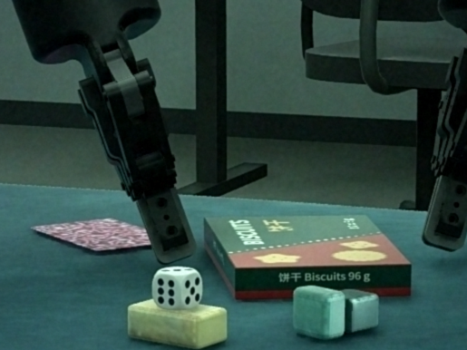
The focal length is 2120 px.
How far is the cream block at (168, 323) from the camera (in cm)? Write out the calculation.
Real span: about 4.7 cm
Edge pixels: (127, 319), (226, 329)
Span in pixels = sqrt((226 - 127)^2 + (329 - 319)^2) = 100 px
Depth = focal length * real span / span in pixels = 2120 * 4.7 / 100 = 99.6 cm
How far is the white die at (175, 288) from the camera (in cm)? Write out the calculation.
Real span: about 2.3 cm
Edge pixels: (152, 288), (201, 288)
Span in pixels = 201 - 152 = 49 px
Depth = focal length * real span / span in pixels = 2120 * 2.3 / 49 = 99.5 cm
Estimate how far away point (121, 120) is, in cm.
109.7
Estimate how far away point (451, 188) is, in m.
1.151
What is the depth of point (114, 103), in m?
1.091
